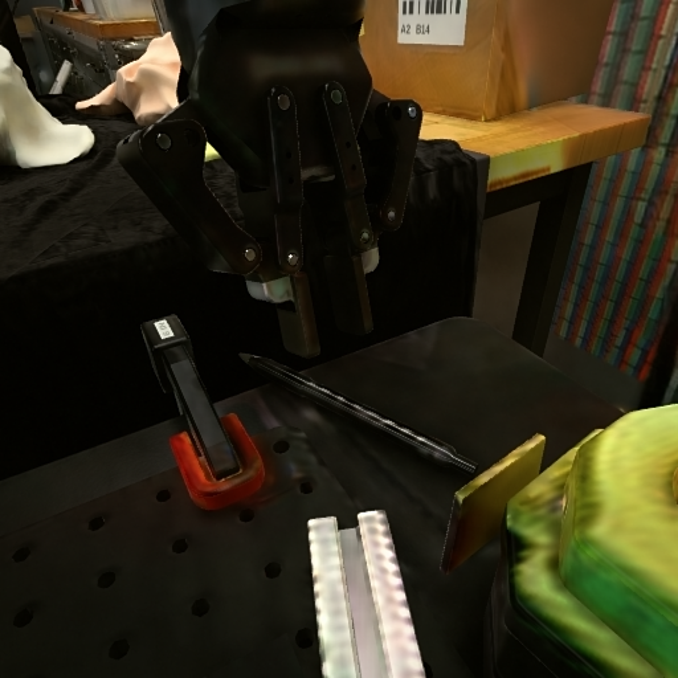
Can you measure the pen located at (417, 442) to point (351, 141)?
Approx. 13.2 cm
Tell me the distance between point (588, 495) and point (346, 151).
Approx. 15.2 cm
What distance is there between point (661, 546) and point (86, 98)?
Approx. 85.8 cm
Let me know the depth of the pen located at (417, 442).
Approx. 22.4 cm
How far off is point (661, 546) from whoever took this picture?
Approx. 10.5 cm
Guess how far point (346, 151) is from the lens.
Approx. 20.3 cm
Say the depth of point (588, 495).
Approx. 11.6 cm
